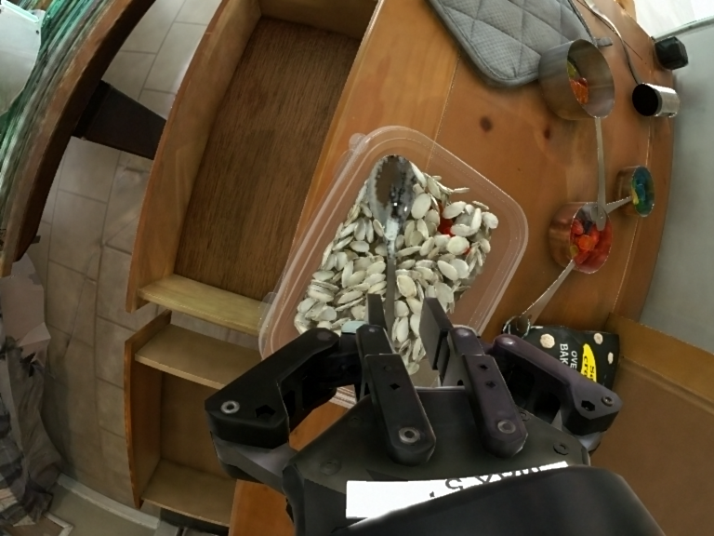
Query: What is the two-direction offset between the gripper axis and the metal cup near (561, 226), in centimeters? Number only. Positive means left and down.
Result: (-17.3, -2.9)
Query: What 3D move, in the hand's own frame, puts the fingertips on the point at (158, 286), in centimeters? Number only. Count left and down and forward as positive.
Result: (30.8, 7.8, 22.4)
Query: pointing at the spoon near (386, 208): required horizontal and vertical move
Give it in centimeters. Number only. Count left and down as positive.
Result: (0.3, -4.4)
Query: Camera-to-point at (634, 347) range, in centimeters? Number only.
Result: 27.4
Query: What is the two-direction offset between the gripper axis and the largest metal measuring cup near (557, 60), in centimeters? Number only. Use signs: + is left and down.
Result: (-16.5, -19.1)
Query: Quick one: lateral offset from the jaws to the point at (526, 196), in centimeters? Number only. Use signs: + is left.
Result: -14.1
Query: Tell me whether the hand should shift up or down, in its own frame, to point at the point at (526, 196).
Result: up
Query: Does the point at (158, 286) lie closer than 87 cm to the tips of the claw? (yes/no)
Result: yes
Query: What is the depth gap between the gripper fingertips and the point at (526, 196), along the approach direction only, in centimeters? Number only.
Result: 13.2
